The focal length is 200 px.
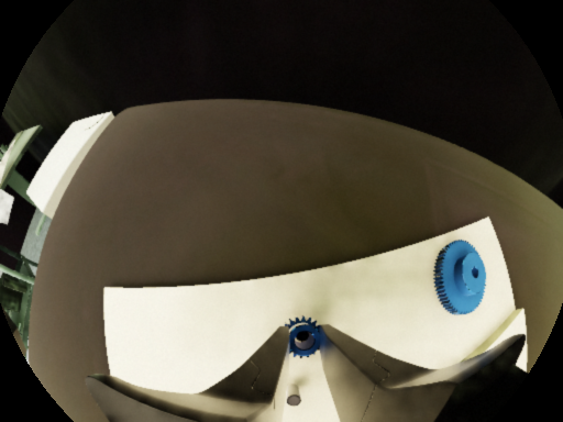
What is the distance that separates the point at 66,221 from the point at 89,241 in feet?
0.24

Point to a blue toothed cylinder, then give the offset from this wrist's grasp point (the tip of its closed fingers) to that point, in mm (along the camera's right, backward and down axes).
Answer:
(305, 351), offset (2, 7, 4)

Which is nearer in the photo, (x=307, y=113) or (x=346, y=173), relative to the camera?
(x=346, y=173)

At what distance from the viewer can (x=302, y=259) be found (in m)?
0.14

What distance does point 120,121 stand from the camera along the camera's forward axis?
230 millimetres

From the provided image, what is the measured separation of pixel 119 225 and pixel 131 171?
0.07m

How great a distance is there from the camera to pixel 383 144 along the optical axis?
7.55 inches

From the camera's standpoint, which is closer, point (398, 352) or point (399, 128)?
point (398, 352)

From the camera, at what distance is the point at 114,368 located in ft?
0.28

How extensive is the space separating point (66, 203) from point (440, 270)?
1.343 ft

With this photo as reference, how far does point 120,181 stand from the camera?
172 millimetres

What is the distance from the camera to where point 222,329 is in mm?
109

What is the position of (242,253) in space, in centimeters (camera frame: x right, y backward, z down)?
(-2.7, -14.0, 3.0)

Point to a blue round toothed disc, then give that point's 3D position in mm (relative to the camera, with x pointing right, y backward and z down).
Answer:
[465,276], at (133, -99, 47)

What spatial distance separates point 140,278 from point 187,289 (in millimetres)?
49

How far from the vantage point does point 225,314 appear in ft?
0.37

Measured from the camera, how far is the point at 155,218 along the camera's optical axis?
0.15 meters

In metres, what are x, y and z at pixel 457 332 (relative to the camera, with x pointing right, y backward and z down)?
(0.140, -0.097, 0.096)

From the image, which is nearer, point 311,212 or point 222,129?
point 311,212
